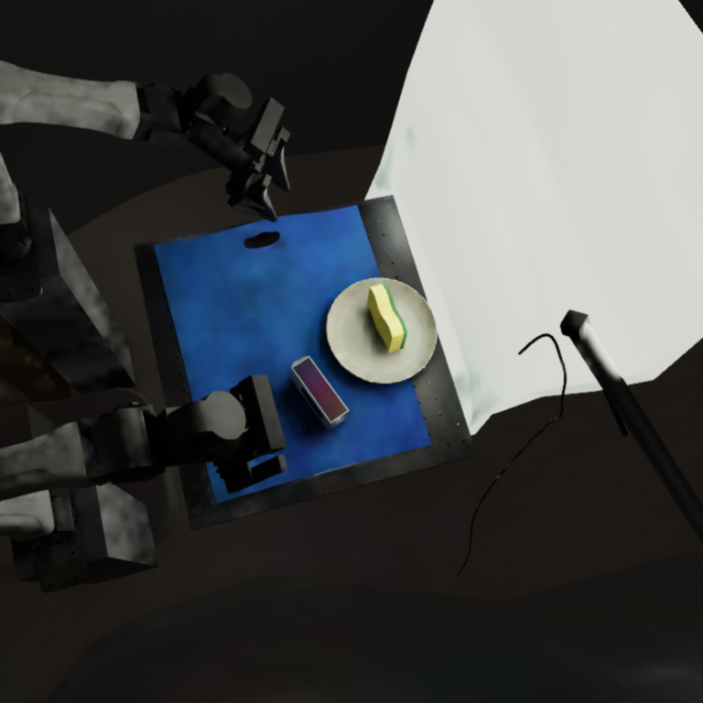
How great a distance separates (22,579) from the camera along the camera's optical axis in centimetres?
114.0

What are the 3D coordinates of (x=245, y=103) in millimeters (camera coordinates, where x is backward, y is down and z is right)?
(-1039, -353, -151)

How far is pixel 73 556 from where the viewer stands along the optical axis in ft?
3.766

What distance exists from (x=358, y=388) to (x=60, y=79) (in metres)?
0.661

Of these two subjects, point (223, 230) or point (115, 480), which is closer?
point (115, 480)

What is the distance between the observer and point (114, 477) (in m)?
0.788

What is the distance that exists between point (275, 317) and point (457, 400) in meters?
0.357

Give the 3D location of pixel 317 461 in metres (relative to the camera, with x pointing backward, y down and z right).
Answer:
(-1.231, 0.186, -0.058)

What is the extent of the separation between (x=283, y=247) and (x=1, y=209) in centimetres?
47.1

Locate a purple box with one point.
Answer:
(326, 405)

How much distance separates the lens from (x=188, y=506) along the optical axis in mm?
1190

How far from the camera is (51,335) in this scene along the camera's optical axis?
5.022 ft

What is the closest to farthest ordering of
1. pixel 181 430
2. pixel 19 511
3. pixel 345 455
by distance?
1. pixel 181 430
2. pixel 19 511
3. pixel 345 455

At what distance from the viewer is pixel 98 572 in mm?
1375

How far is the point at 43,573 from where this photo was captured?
1136 mm

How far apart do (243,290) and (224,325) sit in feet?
0.242

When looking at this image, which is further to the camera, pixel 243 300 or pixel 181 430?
pixel 243 300

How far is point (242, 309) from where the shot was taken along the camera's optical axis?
4.273ft
